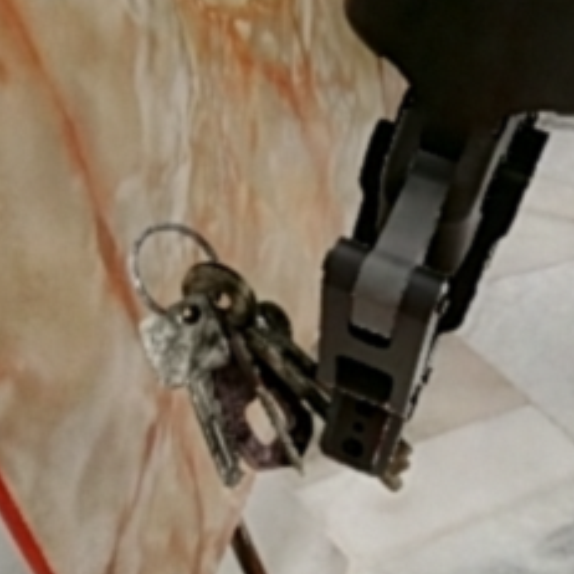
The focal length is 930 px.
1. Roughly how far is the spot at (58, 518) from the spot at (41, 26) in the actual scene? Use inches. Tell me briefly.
The distance is about 10.3 inches.
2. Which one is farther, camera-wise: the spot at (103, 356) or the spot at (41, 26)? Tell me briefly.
the spot at (103, 356)
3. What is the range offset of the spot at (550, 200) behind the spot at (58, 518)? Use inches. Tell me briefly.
About 38.7 inches.
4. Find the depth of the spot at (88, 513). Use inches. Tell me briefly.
Somewhere near 21.5 inches.
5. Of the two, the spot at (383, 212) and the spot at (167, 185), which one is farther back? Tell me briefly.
The more distant is the spot at (167, 185).
